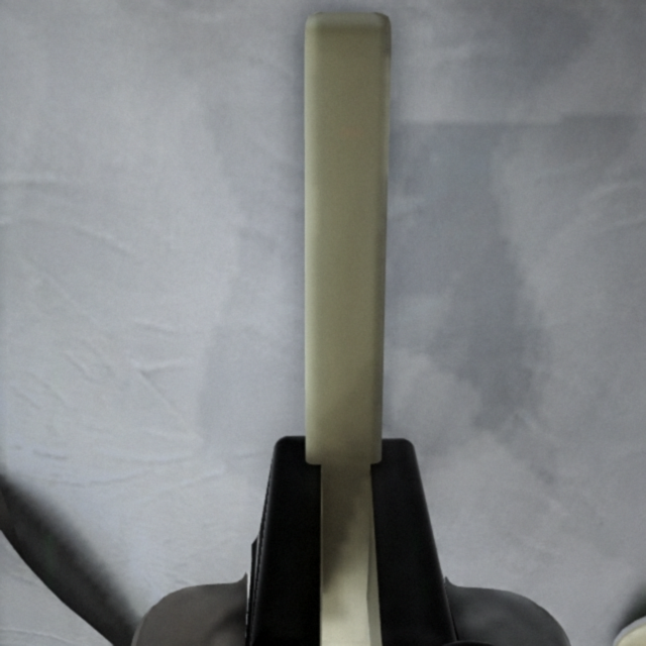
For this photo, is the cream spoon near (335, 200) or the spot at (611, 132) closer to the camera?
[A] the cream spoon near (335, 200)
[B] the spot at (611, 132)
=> A
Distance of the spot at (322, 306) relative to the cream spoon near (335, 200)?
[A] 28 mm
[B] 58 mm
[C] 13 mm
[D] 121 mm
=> C
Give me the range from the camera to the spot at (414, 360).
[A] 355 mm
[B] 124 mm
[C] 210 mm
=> B
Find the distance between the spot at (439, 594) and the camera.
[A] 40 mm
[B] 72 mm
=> B
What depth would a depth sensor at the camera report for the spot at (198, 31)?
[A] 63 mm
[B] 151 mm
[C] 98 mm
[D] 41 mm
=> C
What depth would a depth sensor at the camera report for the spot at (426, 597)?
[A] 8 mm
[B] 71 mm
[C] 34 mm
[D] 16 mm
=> B
